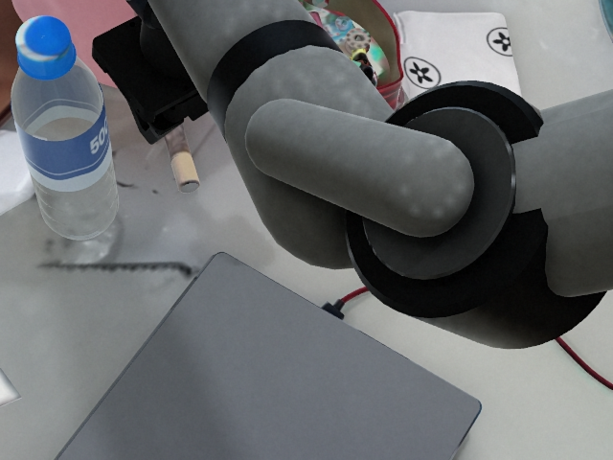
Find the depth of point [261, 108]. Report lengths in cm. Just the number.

47.8

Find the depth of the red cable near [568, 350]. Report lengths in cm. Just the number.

83.5

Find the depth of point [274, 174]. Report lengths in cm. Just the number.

47.3

